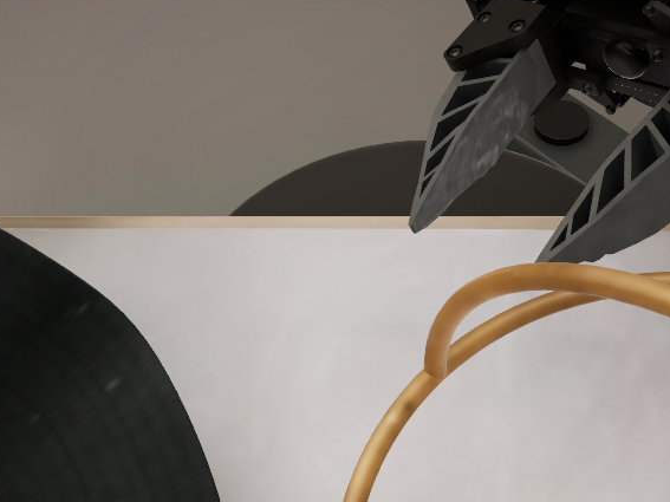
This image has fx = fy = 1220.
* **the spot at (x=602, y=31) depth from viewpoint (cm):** 40.5
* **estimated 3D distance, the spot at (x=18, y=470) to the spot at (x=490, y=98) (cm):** 20.5
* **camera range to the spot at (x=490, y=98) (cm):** 41.2
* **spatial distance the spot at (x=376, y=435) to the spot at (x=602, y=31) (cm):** 18.9
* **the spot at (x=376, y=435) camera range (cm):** 27.8
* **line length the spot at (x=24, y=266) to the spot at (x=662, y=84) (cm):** 22.0
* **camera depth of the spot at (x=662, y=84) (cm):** 40.8
